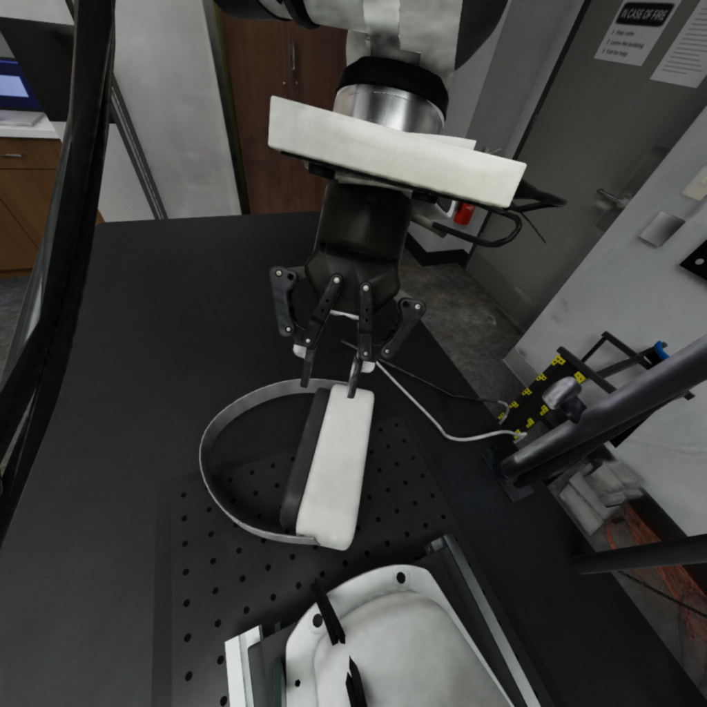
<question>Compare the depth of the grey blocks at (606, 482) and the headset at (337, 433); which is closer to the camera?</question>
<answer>The headset</answer>
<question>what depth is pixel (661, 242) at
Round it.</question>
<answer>114 cm</answer>
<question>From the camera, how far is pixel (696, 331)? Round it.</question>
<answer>111 cm</answer>
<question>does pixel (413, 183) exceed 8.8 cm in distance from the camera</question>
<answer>Yes</answer>
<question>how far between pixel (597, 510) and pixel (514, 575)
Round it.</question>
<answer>154 cm</answer>
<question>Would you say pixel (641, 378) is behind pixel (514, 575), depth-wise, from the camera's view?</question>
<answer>No</answer>
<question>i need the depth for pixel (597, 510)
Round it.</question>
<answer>139 cm</answer>
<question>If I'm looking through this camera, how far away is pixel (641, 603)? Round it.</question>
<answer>119 cm</answer>
